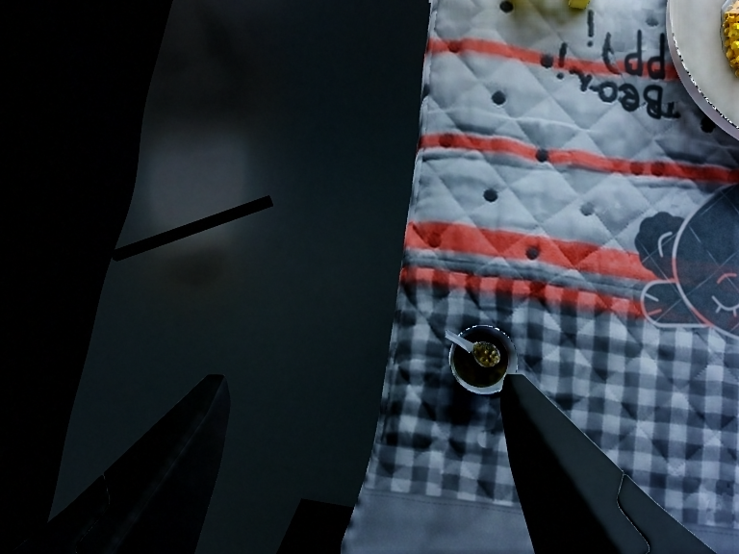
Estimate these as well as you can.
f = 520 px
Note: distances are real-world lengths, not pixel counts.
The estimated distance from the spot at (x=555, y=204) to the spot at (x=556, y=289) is 5.7 centimeters.
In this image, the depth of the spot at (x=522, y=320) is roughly 33.6 centimeters.
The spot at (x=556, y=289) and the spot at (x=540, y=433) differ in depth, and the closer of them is the spot at (x=540, y=433).
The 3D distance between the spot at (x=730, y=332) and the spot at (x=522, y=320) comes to 13.4 centimeters.
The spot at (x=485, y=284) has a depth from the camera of 33.9 centimeters.
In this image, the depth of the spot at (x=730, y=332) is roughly 33.6 centimeters.
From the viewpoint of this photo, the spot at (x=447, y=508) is 31.6 centimeters away.
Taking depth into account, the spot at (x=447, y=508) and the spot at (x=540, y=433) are 24.1 centimeters apart.
